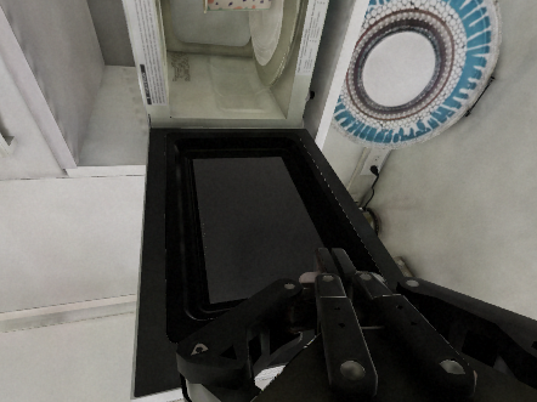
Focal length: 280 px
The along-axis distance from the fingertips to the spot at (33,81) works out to 0.226 m.
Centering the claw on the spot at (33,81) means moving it 0.315 m to the left and 0.133 m up.
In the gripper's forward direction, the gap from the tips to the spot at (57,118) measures 0.261 m.
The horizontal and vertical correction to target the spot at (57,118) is 0.321 m to the left and 0.095 m up.
